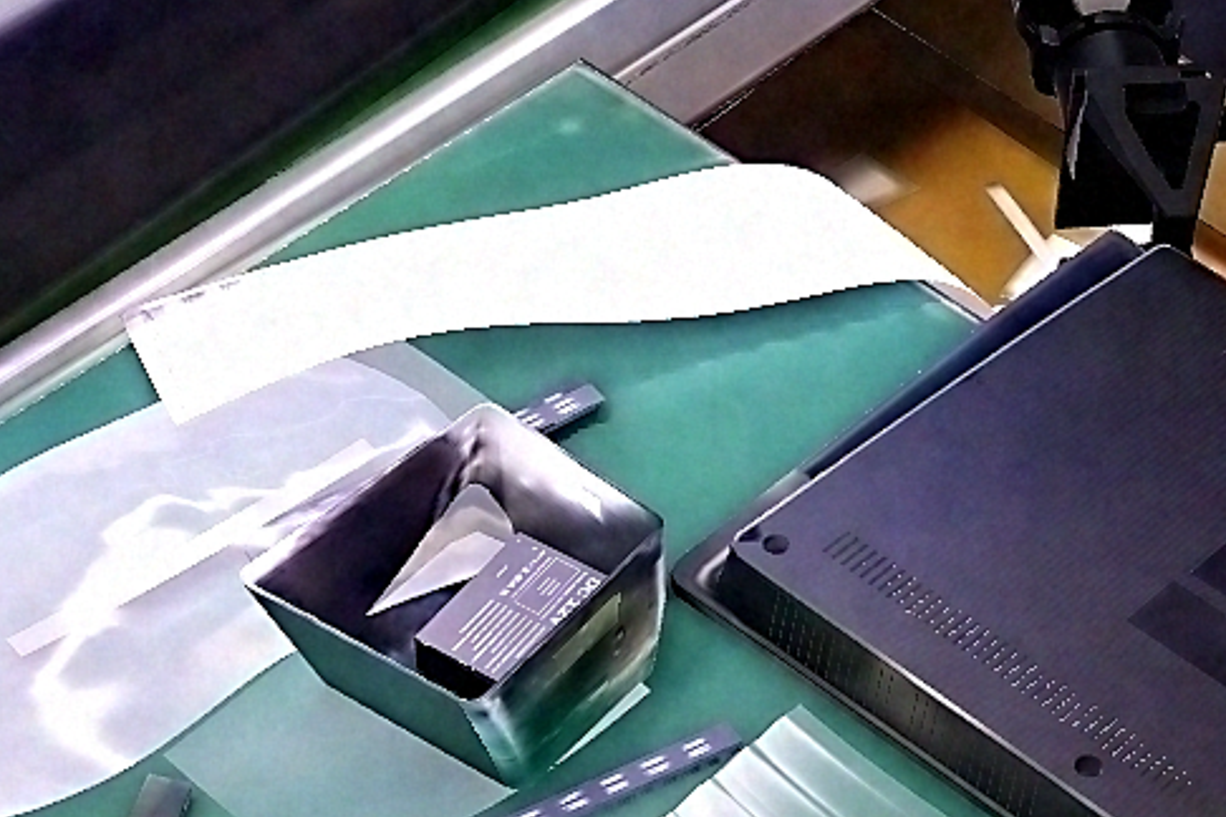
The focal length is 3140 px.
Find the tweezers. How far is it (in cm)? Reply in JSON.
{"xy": [165, 805], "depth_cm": 121.5}
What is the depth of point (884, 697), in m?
1.262
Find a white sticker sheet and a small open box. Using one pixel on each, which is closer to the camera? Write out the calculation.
White sticker sheet: pixel (619, 258), depth ≈ 146.6 cm
Small open box: pixel (422, 485), depth ≈ 130.1 cm
Compare the depths: 130.1 < 146.6
Closer: small open box
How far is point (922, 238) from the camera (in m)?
2.061
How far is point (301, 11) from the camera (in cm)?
149.6
